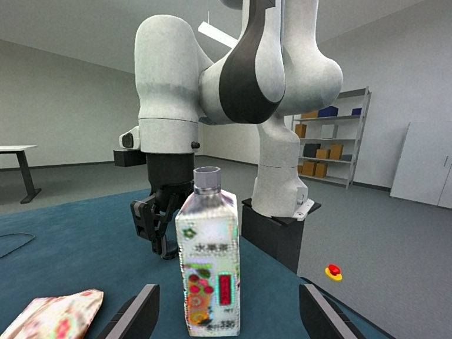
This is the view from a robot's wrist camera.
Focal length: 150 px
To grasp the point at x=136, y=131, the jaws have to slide left.
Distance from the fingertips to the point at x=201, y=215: 57 millimeters.
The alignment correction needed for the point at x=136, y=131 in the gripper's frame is 133 millimeters left and 142 millimeters up.
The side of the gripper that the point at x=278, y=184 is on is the right.
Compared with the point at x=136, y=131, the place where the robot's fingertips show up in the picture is lower.
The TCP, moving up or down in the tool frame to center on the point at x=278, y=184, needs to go 58 millimeters up.
